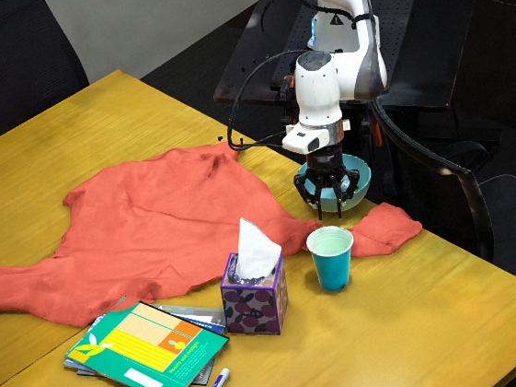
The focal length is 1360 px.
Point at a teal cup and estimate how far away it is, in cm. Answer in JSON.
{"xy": [334, 272], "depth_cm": 283.4}
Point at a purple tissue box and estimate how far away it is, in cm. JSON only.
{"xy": [262, 298], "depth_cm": 273.7}
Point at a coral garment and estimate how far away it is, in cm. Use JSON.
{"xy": [178, 216], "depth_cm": 313.8}
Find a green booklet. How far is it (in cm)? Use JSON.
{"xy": [137, 346], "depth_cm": 279.3}
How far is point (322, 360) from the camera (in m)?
2.722
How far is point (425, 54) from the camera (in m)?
3.477
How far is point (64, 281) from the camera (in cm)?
298.2
